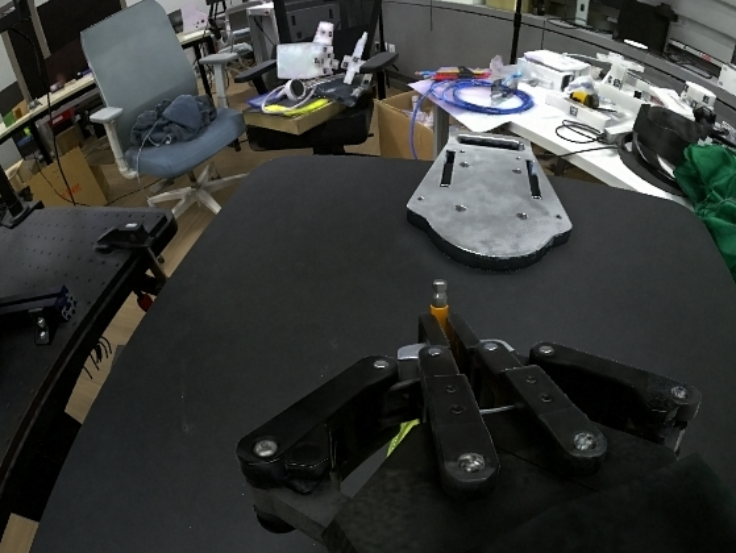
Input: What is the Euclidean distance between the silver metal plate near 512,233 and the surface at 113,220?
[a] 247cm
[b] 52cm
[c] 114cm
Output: [b] 52cm
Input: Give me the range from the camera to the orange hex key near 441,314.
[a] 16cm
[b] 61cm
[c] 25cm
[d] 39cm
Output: [a] 16cm
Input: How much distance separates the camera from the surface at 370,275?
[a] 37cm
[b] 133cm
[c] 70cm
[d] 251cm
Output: [a] 37cm
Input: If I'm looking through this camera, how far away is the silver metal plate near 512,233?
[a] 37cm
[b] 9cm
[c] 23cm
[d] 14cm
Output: [a] 37cm
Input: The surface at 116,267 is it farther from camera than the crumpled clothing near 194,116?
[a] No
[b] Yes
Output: [a] No
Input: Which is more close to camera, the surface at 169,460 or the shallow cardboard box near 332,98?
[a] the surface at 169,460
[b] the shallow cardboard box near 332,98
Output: [a] the surface at 169,460
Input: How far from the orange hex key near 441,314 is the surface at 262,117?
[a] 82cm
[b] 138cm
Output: [b] 138cm
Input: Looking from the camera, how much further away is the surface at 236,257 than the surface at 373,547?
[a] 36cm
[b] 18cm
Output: [a] 36cm
